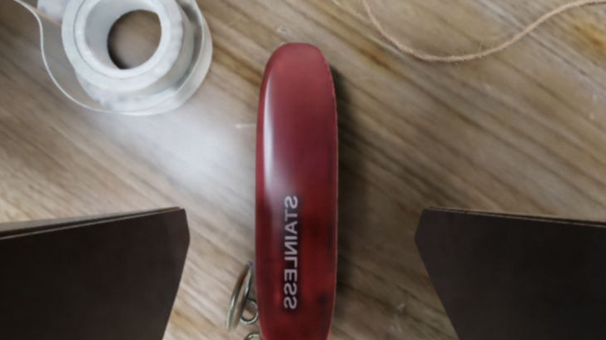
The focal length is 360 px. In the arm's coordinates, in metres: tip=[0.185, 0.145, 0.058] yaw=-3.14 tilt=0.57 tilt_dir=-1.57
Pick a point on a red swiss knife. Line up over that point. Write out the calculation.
Red swiss knife: pixel (291, 142)
Spot straight below the gripper: (295, 202)
Offset right in the image ≈ -0.001 m
Offset up in the image ≈ 0.020 m
Image right, in the arm's axes = (cos(yaw), sin(yaw)) = (cos(-3.14), sin(-3.14)) = (-1.000, -0.002)
Image up, in the arm's axes = (-sin(yaw), cos(yaw)) = (0.002, -1.000)
Move = offset right · image right + offset up · image up = -0.001 · (-1.000, -0.002) + 0.020 · (0.002, -1.000) = (0.001, -0.020) m
New position = tip + move = (0.185, 0.145) + (0.001, -0.020) = (0.186, 0.125) m
Distance to move = √(0.001² + (-0.020)²) = 0.02002 m
Already lined up (within 0.02 m)? 0.02002 ≥ 0.02, so no
